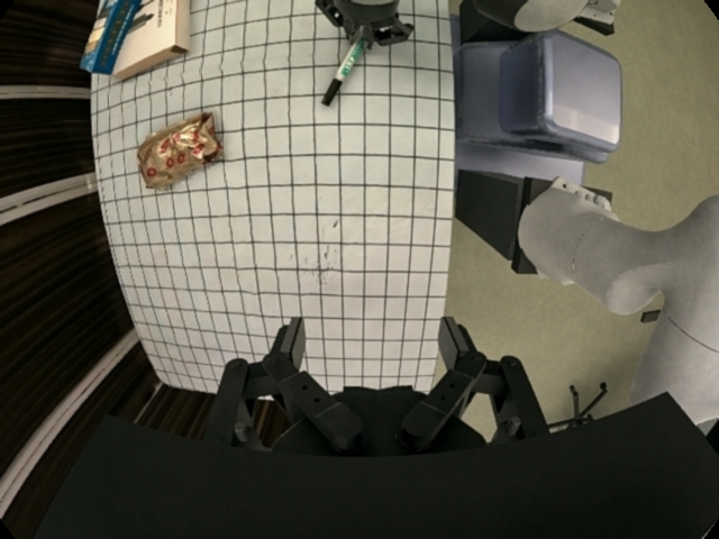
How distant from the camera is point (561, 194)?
0.393 m

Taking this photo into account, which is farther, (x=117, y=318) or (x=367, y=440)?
(x=117, y=318)

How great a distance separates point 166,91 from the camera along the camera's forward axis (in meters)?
0.387

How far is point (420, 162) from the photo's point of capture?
0.444 meters

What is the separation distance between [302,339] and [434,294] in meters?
0.393

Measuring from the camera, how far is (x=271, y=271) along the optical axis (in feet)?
1.692

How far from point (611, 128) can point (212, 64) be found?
706mm

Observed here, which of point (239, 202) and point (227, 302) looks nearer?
point (239, 202)

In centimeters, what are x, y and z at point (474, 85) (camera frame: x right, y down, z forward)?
(25.5, -40.7, 54.8)

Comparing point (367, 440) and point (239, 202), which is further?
point (239, 202)

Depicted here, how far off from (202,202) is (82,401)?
58.0 cm

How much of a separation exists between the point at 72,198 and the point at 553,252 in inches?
36.64

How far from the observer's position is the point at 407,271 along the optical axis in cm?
51.4

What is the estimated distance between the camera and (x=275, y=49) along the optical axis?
1.222ft

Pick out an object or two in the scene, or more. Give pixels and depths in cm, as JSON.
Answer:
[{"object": "blue long box", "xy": [100, 62], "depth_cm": 28.5}, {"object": "marker", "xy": [352, 53], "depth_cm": 36.2}, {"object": "gold foil snack bag", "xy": [175, 148], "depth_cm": 39.6}, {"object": "white cardboard box", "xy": [169, 34], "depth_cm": 31.0}]

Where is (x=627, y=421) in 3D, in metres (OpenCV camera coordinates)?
(0.039, 0.022, 0.027)

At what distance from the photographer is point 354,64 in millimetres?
385

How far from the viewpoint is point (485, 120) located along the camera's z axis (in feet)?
1.837
